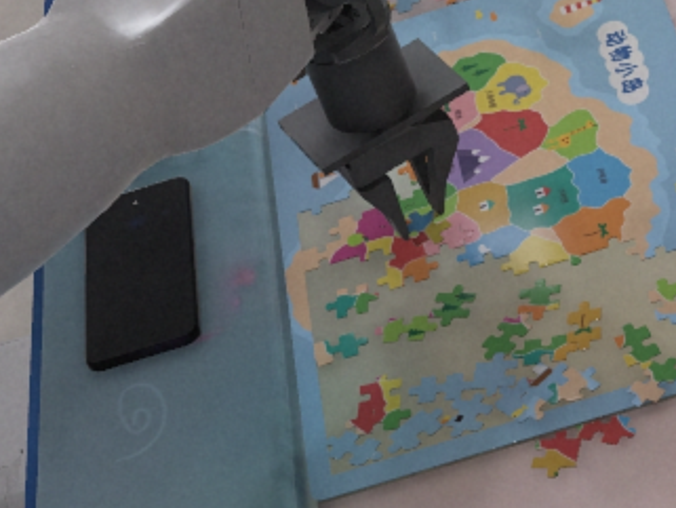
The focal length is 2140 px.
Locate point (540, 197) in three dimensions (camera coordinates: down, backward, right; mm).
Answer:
(-37, -1400, 132)

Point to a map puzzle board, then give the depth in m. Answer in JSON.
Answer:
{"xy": [607, 106], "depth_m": 1.447}

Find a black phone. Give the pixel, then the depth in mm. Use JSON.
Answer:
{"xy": [125, 315], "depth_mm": 1411}

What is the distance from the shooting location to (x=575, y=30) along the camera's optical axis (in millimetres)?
1520

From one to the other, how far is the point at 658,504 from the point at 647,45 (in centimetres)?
41.3

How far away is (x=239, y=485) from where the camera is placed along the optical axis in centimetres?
127.3

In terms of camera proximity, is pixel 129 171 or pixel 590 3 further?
pixel 590 3

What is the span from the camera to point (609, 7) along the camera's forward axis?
5.013 feet

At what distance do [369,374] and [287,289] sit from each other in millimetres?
109

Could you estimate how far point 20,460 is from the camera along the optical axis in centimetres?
178.4

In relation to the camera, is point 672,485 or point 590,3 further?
point 590,3

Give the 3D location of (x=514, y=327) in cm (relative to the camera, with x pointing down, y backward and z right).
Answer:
(4.5, -131.8, 10.9)

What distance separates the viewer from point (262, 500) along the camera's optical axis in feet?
4.129

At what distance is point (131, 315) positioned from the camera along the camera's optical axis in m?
1.409

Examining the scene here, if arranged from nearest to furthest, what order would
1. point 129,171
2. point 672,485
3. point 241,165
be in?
point 129,171, point 672,485, point 241,165

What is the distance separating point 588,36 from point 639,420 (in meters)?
0.372

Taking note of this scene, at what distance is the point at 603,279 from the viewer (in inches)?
52.22

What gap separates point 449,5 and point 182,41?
53.8 cm

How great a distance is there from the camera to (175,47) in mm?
1090
